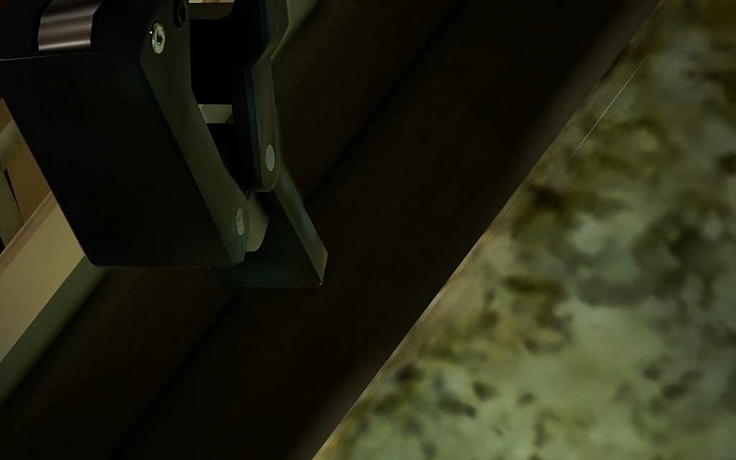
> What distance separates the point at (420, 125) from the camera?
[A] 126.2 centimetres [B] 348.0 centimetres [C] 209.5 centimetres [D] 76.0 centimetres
D
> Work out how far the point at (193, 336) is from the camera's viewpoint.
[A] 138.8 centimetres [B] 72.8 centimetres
B
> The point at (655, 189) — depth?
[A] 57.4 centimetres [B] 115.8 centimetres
A
